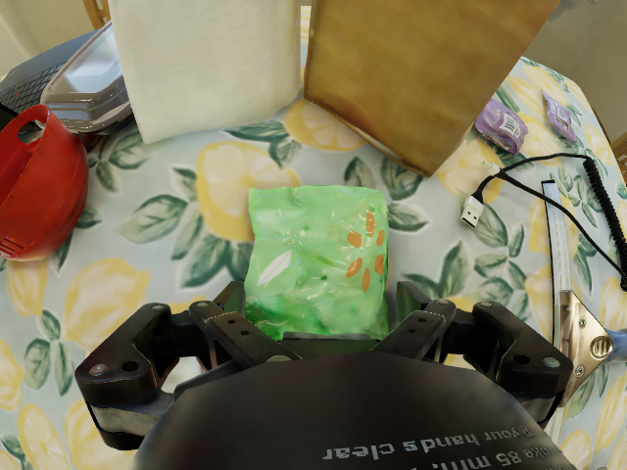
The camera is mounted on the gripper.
tcp to the black cable at x=473, y=213 along the approach axis, how far
Give it in inches. Answer: approx. 0.8 inches
tcp to the purple packet at x=497, y=127 along the approach axis, how far
Give it in inches. Answer: approx. 2.4 inches
tcp to the spot at pixel x=461, y=184 along the approach axis, how far
Give it in inches. Answer: approx. 1.6 inches
tcp to the spot at pixel x=222, y=255 along the approach axis, how far
Give it in inches. Answer: approx. 0.3 inches
Looking at the image, is the purple packet at x=497, y=127 situated on the gripper's left or right? Answer: right
